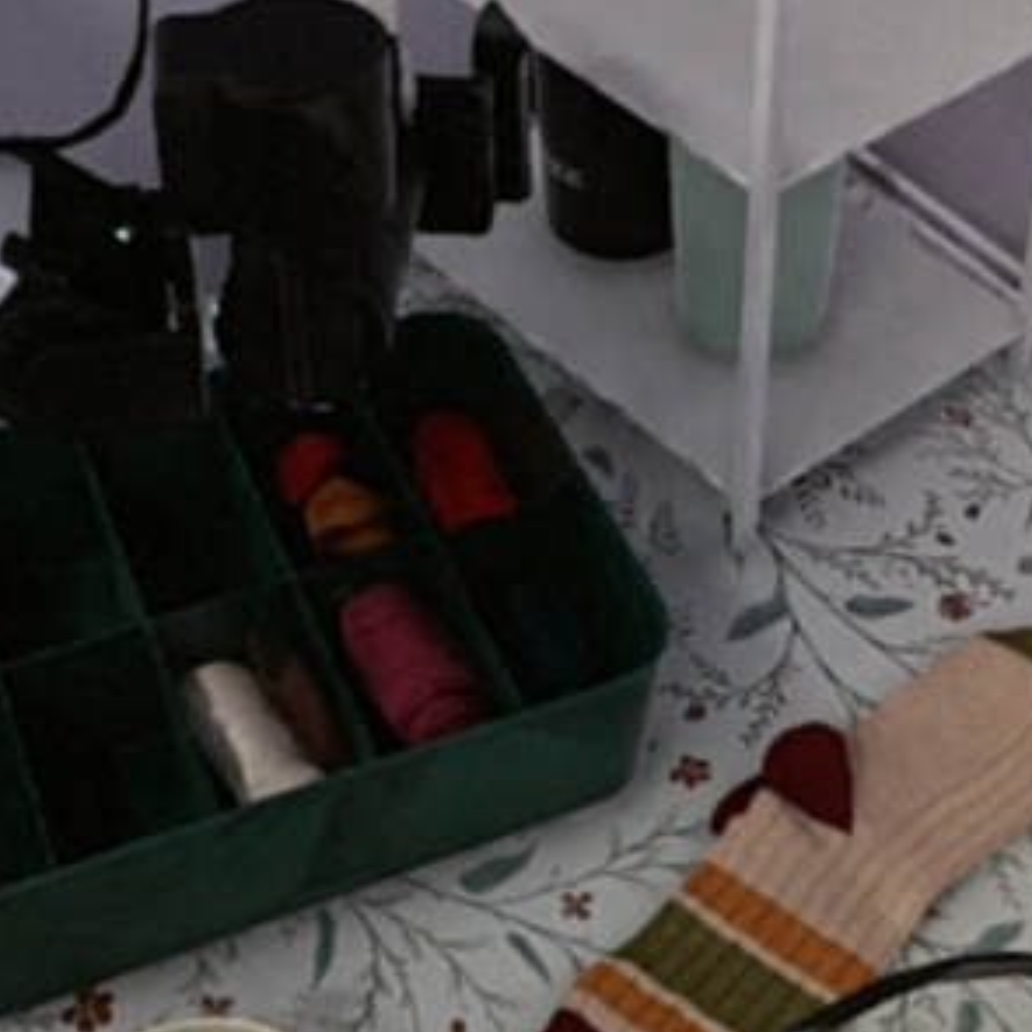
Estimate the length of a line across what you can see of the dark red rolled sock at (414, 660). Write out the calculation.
Actual span ≈ 3.9 cm
Edges: (367, 688), (454, 638)
Span in pixels = √((454 − 367)² + (688 − 638)²) = 100 px
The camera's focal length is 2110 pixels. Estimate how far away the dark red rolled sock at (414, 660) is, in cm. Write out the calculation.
Distance = focal length × actual span / span in pixels = 2110 × 3.9 / 100 = 82.3 cm
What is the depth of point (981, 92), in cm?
112.3
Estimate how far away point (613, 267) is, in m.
1.05
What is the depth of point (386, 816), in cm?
78.8
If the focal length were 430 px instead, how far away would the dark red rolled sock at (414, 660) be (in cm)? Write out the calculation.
Distance = focal length × actual span / span in pixels = 430 × 3.9 / 100 = 16.8 cm
